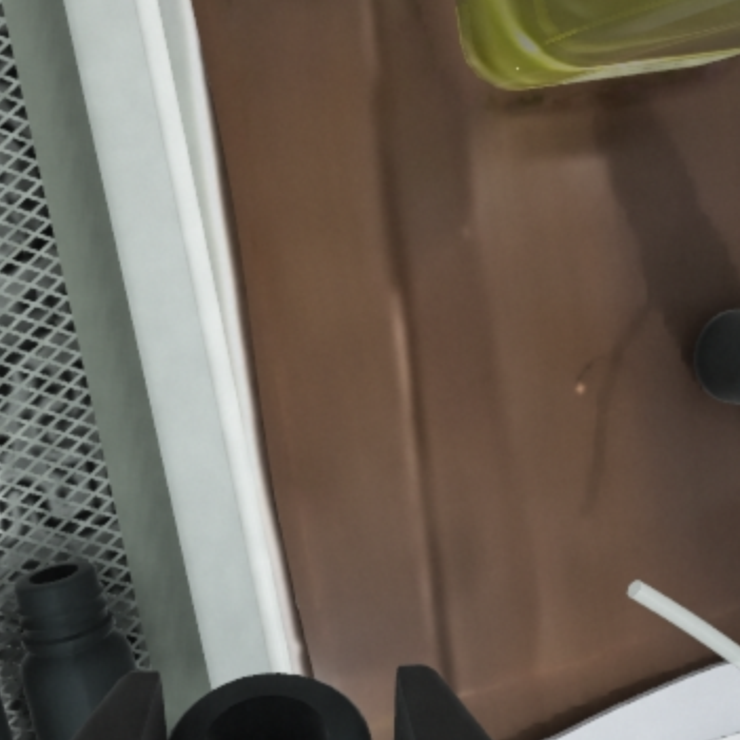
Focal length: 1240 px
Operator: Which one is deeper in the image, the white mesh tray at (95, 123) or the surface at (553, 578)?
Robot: The surface at (553, 578)
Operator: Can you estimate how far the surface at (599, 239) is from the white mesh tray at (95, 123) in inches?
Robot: Around 5.1 inches
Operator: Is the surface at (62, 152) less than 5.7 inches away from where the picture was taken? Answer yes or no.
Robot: No
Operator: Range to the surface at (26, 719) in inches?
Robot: Around 10.4 inches
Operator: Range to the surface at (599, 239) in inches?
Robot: Around 12.1 inches
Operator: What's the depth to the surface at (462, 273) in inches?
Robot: Around 11.6 inches
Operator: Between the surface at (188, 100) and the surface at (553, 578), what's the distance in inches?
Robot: Around 5.7 inches
